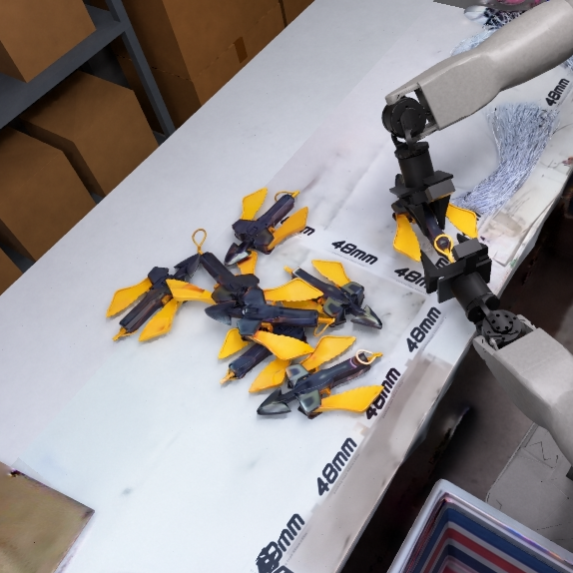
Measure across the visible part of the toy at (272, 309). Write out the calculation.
Real span ≈ 14.6 cm
Opposite edges: (252, 341), (293, 278)
Span in pixels = sqrt((293 - 252)^2 + (341 - 278)^2) = 75 px
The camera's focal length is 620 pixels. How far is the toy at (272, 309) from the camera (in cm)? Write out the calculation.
Distance = focal length * real span / span in pixels = 620 * 14.6 / 75 = 120.7 cm
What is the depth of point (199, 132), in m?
1.564
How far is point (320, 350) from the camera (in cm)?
113.4
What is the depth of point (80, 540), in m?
1.006
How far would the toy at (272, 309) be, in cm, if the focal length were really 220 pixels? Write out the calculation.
Distance = focal length * real span / span in pixels = 220 * 14.6 / 75 = 42.8 cm
